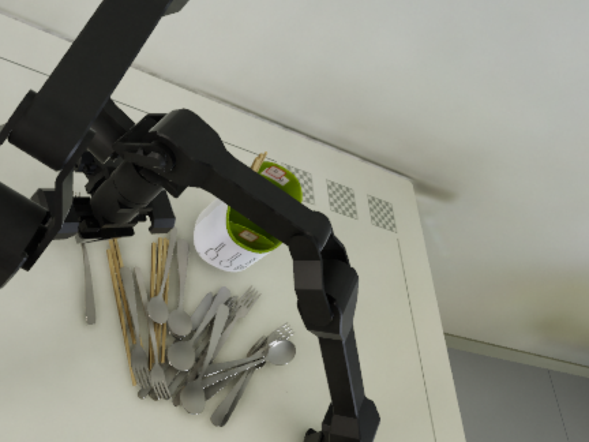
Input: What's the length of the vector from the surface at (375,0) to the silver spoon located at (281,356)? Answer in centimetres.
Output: 59.4 centimeters
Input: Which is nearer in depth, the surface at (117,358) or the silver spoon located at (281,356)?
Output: the surface at (117,358)
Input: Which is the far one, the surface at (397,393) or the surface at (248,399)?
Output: the surface at (397,393)
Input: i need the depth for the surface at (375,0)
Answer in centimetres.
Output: 111.5 centimeters
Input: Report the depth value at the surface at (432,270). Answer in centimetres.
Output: 203.8 centimeters
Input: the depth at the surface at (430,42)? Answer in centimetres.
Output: 121.1 centimeters
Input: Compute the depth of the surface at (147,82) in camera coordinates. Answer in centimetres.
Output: 118.5 centimeters
